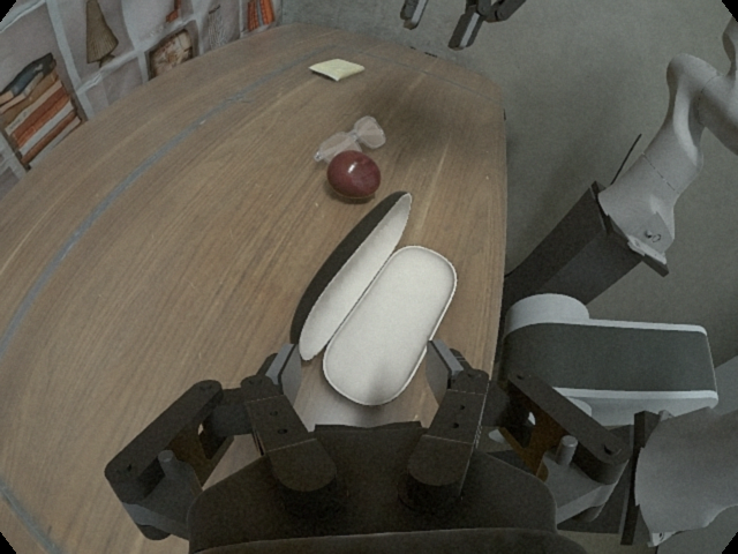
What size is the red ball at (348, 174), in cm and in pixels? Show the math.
Actual size ≈ 5.7 cm
Edge pixels: (326, 174), (380, 174)
Size in pixels = 380 − 326 = 54 px
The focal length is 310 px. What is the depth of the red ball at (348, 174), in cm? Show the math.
Distance = focal length × actual size / size in pixels = 310 × 5.7 / 54 = 32.7 cm
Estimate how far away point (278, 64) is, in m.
0.540
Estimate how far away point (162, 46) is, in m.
0.425
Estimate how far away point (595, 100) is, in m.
0.683
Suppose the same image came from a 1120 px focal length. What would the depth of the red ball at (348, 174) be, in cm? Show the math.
Distance = focal length × actual size / size in pixels = 1120 × 5.7 / 54 = 118.2 cm
